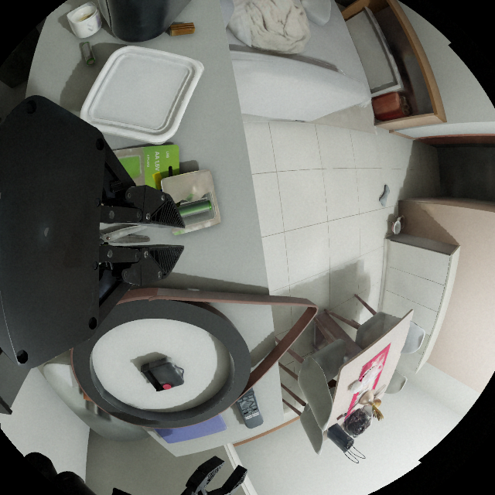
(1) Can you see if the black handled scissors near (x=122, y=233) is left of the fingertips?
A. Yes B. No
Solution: A
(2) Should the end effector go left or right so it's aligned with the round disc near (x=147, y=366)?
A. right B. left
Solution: B
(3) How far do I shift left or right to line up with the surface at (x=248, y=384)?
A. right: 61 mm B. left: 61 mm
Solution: A
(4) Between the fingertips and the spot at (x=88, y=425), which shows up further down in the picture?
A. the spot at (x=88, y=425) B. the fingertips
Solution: A
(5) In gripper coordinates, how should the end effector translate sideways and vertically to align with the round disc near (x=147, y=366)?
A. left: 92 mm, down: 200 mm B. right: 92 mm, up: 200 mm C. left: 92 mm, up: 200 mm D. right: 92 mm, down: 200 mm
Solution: A
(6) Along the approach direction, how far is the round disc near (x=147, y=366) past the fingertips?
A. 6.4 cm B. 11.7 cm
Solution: A
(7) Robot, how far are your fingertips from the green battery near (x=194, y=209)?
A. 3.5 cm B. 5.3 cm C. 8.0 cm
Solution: C
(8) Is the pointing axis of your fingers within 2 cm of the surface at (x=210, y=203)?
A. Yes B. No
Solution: B
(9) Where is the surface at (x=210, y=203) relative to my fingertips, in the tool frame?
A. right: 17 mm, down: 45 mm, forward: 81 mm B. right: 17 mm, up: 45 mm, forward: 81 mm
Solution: B
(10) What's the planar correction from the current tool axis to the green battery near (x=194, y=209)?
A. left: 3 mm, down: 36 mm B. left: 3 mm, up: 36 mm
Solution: B
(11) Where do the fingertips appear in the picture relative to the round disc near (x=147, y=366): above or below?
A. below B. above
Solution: B
